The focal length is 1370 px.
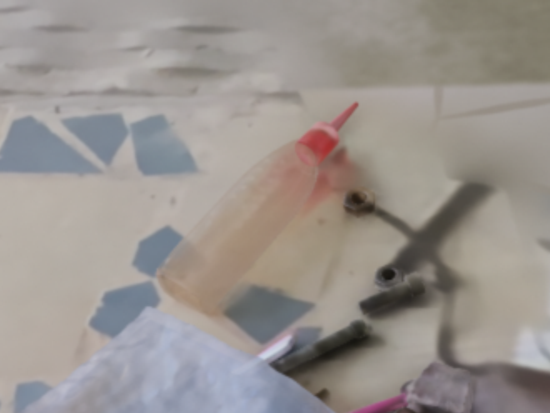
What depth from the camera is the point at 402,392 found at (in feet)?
2.077

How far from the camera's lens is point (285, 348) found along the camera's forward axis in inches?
26.28

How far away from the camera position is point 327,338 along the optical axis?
0.671m

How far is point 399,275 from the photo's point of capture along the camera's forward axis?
69.0 cm

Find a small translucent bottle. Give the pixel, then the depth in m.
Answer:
[205,275], 0.696 m
